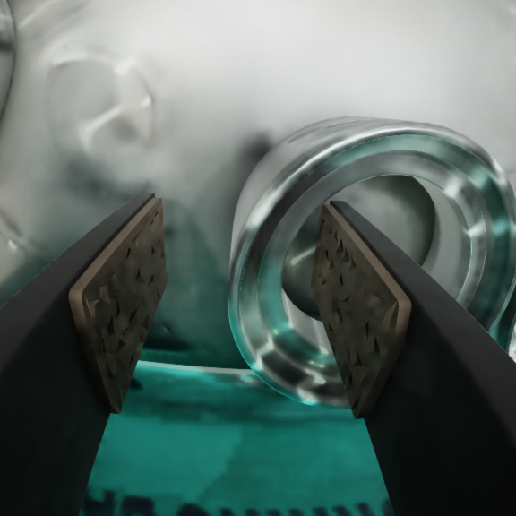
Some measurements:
left/right shift for the point at (7, 66):
Left 7.3 centimetres
the point at (7, 66) camera distance:
6.5 centimetres
